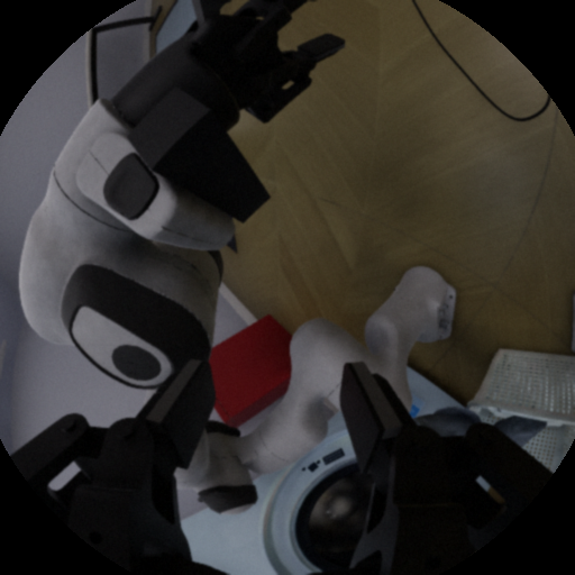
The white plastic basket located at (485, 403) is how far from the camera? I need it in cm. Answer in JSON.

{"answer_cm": 26.4}

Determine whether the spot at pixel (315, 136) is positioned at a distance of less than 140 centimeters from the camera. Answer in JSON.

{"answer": true}

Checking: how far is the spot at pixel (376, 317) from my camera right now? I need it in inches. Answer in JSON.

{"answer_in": 16.1}

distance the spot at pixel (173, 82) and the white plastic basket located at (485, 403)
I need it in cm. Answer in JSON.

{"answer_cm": 57.0}

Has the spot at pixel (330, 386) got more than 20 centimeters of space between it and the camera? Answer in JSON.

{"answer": true}

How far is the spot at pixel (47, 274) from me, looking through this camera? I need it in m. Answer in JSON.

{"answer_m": 0.078}

